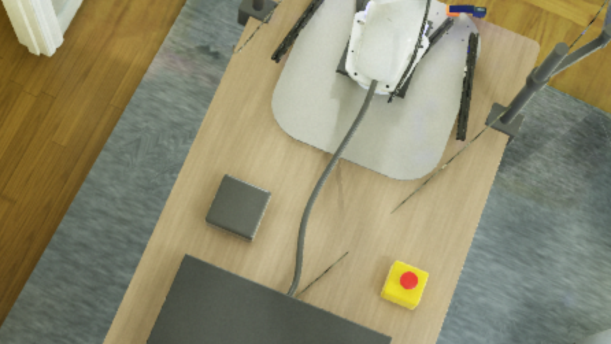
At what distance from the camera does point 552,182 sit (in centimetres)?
330.2

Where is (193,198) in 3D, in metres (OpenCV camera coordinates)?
(-0.252, 0.059, 2.410)

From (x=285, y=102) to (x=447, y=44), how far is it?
0.420 m

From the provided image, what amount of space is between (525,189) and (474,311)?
418 millimetres

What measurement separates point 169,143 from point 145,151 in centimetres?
7.4

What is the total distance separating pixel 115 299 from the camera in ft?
10.111

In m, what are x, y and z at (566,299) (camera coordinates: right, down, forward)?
(0.783, 0.382, 3.200)

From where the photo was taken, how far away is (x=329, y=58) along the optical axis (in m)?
2.531

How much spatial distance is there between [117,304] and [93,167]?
0.421 metres

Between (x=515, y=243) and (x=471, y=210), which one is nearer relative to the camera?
(x=471, y=210)

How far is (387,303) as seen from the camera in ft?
7.819

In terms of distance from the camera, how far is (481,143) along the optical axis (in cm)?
251.4

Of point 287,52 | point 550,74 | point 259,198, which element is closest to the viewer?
point 550,74

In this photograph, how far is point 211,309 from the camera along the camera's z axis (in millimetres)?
2252

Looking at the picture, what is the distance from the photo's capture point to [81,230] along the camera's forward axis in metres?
3.130

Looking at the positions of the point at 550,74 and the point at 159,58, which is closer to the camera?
the point at 550,74

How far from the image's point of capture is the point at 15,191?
3.153m

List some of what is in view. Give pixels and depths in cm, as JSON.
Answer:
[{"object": "small computer", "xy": [250, 204], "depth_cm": 236.4}, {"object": "emergency stop box", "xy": [414, 280], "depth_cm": 231.2}]
